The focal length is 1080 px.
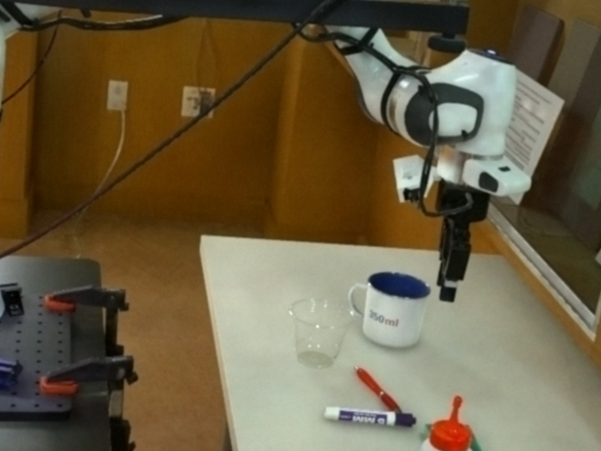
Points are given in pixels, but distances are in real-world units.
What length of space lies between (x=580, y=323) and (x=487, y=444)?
26.4 cm

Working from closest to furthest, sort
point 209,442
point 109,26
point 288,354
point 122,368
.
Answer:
1. point 109,26
2. point 122,368
3. point 288,354
4. point 209,442

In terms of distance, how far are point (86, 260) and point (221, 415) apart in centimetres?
136.7

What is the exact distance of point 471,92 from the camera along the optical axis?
1.421 m

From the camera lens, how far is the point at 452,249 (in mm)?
1485

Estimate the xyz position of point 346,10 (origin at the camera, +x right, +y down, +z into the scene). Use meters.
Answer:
(0.035, -0.161, 0.809)

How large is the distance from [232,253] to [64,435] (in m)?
0.779

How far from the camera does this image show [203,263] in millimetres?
1913

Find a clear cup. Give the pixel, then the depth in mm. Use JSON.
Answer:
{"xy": [322, 334], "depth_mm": 1519}

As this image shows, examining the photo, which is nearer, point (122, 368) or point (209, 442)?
point (122, 368)

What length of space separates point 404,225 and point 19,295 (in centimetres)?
224.2

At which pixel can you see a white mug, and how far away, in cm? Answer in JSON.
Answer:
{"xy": [387, 298], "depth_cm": 162.0}

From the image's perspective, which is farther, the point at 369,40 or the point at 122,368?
the point at 369,40

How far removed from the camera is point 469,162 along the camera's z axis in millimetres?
1466

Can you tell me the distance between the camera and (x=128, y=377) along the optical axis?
4.135ft

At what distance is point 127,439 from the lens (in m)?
1.288

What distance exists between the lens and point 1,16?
1.196 metres

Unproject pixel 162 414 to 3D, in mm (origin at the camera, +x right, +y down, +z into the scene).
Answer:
(-366, 501, 2870)

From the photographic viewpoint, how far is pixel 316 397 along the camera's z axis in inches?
58.07
